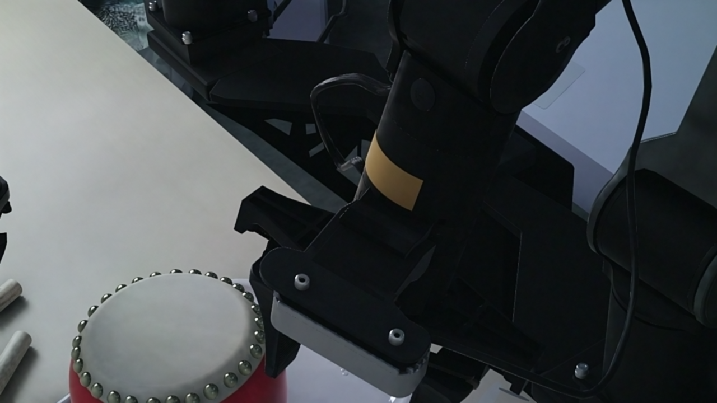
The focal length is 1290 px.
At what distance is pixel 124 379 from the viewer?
0.779 m

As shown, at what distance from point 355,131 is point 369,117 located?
4.5 cm

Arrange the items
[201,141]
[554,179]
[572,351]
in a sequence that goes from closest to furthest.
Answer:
[572,351], [554,179], [201,141]

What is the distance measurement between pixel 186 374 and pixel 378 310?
0.870 ft

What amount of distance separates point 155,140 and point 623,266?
0.522 m

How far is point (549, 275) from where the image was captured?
0.961 m

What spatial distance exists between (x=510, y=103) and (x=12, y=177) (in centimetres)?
68.5

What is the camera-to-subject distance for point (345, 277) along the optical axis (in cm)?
55.4

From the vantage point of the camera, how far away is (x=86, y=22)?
131.6cm

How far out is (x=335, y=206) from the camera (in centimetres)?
224.5

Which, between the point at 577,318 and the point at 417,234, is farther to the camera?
the point at 577,318

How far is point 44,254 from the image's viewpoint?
1040 millimetres

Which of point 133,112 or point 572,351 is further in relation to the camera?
point 133,112

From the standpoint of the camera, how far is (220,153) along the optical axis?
1.132 meters

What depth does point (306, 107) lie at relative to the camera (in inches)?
45.34

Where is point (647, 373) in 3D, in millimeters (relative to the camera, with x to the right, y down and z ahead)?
(174, 104, 780)

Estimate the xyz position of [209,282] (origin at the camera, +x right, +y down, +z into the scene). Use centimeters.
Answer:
(-9.7, 5.3, 84.1)
